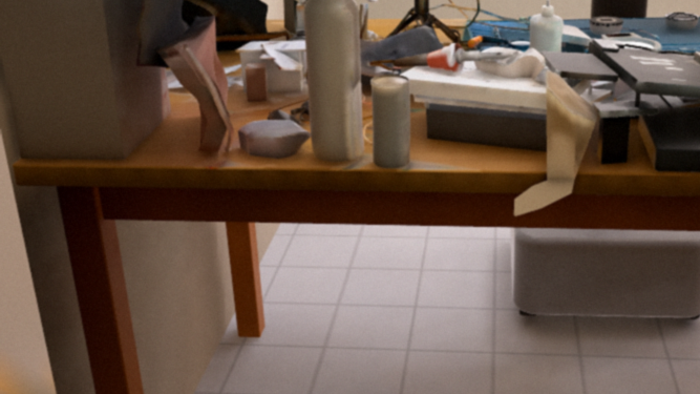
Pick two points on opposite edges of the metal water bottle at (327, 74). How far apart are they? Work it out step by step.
Actual size ≈ 7.1 cm
Edges: (307, 75), (360, 73)
Apparent size = sqrt((360 - 307)^2 + (75 - 73)^2) = 53 px
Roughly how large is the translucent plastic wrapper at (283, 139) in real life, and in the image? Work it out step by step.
Actual size ≈ 10.1 cm
Edges: (239, 139), (308, 139)
Apparent size = 308 - 239 = 69 px
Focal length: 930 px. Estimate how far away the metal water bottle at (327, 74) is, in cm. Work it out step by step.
Depth = focal length * actual size / apparent size = 930 * 7.1 / 53 = 124.6 cm
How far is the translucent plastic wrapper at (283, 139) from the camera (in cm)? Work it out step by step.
Depth = focal length * actual size / apparent size = 930 * 10.1 / 69 = 136.1 cm
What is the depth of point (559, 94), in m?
1.202
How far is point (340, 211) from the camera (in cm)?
134.0
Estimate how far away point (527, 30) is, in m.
1.913
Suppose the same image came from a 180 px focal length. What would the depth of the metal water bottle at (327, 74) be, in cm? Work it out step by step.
Depth = focal length * actual size / apparent size = 180 * 7.1 / 53 = 24.1 cm
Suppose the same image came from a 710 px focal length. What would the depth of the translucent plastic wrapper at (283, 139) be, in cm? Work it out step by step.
Depth = focal length * actual size / apparent size = 710 * 10.1 / 69 = 103.9 cm
